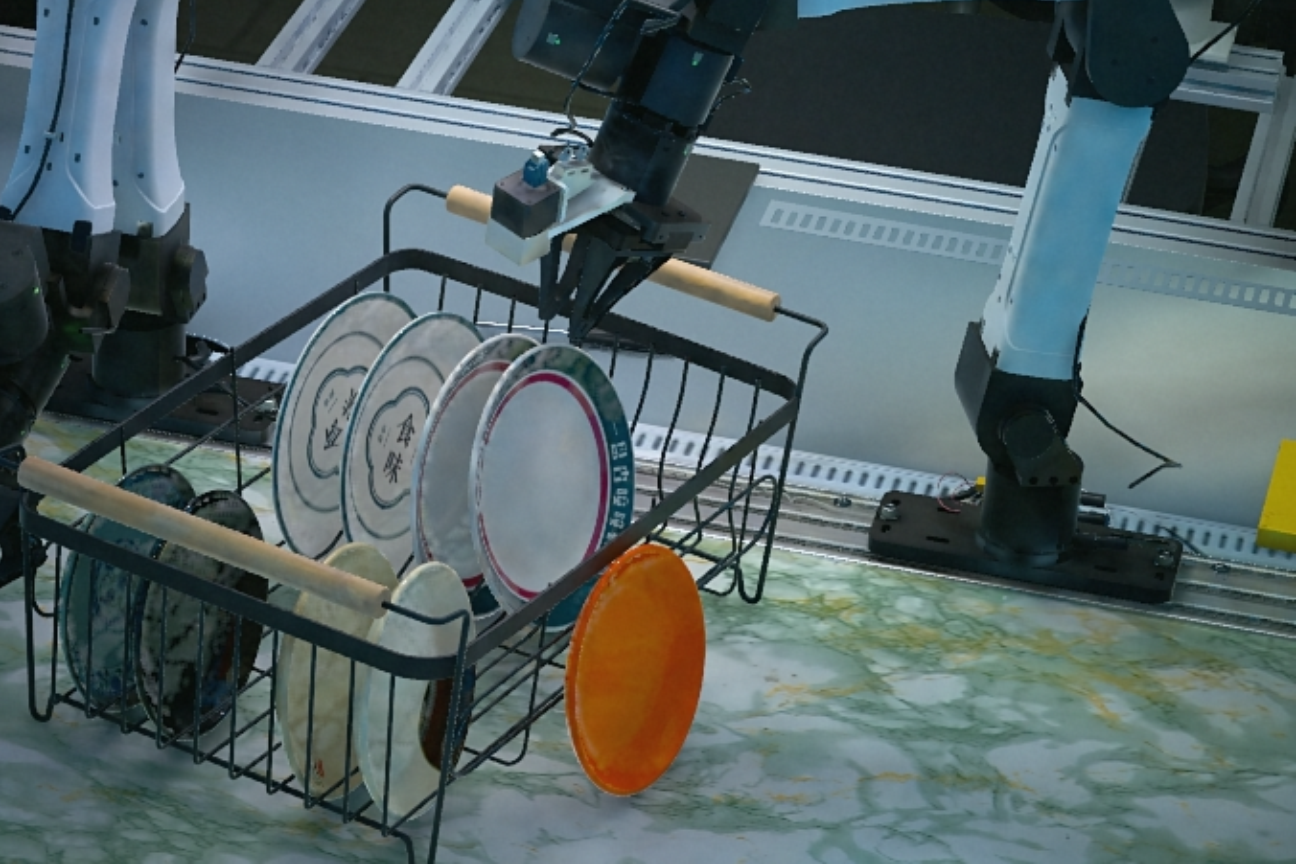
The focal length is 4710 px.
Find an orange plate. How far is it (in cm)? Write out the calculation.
Pixel: (627, 702)
Endpoints: (618, 796), (650, 544)
Apparent size = √((650 - 618)² + (796 - 544)²) = 254 px
True size ≈ 15.0 cm
Distance = focal length × true size / apparent size = 4710 × 15.0 / 254 = 278.1 cm
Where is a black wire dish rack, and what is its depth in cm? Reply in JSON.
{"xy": [52, 485], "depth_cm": 269.4}
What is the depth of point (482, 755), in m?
2.781
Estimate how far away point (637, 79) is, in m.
2.854
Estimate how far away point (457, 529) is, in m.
2.947
